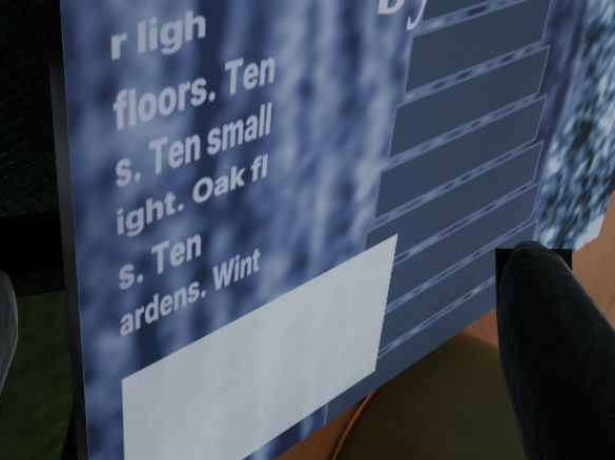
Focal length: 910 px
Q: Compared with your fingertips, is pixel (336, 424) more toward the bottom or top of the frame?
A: bottom
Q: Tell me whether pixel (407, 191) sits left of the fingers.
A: no
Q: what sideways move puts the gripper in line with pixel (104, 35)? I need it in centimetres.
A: left by 2.3 cm
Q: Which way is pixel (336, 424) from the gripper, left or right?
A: right
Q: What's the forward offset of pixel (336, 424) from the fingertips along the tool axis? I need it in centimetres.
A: 11.2 cm
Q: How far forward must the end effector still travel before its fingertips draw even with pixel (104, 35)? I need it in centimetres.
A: 4.8 cm
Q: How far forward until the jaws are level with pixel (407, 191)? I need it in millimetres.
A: 101 mm
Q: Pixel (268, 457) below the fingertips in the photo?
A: yes
